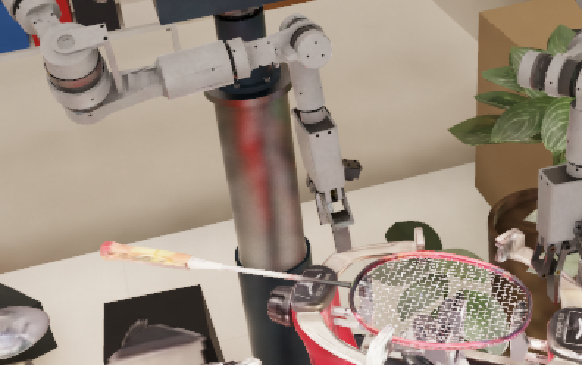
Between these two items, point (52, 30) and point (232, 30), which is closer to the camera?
point (52, 30)

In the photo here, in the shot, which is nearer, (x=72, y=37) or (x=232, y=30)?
(x=72, y=37)

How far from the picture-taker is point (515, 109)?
1911 millimetres

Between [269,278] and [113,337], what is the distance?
66.9 centimetres

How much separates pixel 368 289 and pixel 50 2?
0.579 metres

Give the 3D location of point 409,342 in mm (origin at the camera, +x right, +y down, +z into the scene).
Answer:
(156, 210, 1147)

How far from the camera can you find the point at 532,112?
190.2 cm

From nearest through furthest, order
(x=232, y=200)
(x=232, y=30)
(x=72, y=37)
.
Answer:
(x=72, y=37) < (x=232, y=30) < (x=232, y=200)

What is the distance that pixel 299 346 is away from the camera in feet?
5.910

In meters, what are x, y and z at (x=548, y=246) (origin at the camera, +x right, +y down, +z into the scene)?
(0.343, 0.085, 1.164)

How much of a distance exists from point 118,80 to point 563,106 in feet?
3.758

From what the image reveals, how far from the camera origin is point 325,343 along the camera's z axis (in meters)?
1.187

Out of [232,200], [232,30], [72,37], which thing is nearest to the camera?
[72,37]

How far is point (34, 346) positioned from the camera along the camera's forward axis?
2717 millimetres

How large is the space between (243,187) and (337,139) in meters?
0.437

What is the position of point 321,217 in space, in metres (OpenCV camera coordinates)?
(0.046, 0.053, 1.338)

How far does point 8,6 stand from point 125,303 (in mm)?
1320

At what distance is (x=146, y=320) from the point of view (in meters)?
2.223

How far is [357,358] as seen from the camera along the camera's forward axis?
1155 millimetres

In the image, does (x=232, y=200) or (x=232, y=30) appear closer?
(x=232, y=30)

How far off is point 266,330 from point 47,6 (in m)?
0.908

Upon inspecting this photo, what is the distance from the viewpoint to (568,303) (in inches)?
47.83

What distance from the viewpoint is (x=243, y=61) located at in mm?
1084
